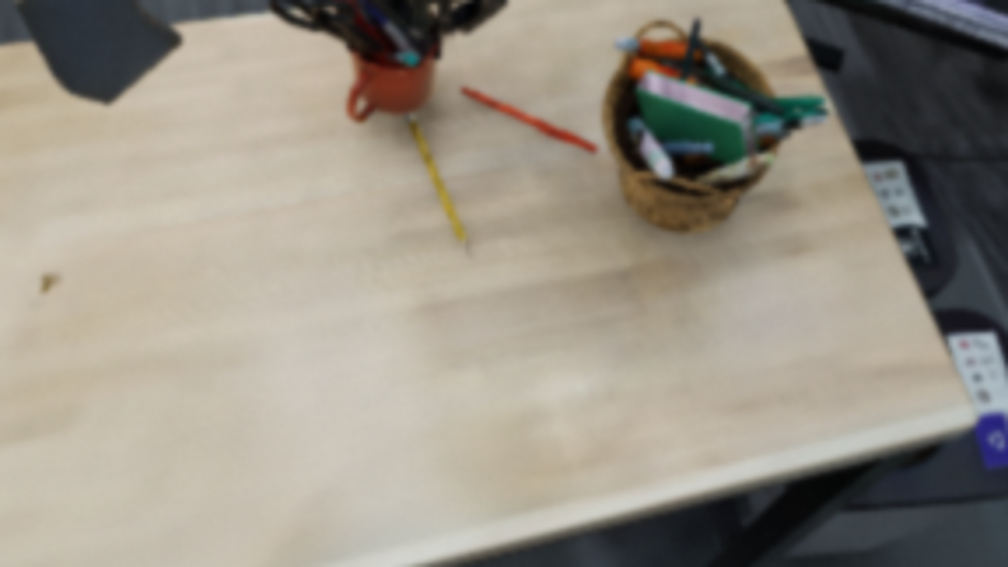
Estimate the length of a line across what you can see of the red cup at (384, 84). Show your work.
Physical span ≈ 8.1 cm
Edge pixels: (354, 84), (437, 84)
Span in the image = 437 - 354 = 83 px
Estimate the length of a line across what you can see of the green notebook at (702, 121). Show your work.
Physical span ≈ 11.1 cm
Edge pixels: (637, 99), (758, 140)
Span in the image = sqrt((758 - 637)^2 + (140 - 99)^2) = 128 px
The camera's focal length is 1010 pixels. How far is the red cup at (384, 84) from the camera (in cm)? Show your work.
Distance from the camera = focal length * physical span / span in the image = 1010 * 8.1 / 83 = 98.6 cm
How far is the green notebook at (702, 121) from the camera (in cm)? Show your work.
Distance from the camera = focal length * physical span / span in the image = 1010 * 11.1 / 128 = 87.6 cm
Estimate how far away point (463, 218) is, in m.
0.963
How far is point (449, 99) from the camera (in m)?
1.026
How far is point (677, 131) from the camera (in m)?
0.898
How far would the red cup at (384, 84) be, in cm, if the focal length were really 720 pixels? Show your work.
Distance from the camera = focal length * physical span / span in the image = 720 * 8.1 / 83 = 70.3 cm
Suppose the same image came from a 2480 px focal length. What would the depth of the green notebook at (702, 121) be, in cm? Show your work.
Distance from the camera = focal length * physical span / span in the image = 2480 * 11.1 / 128 = 215.1 cm
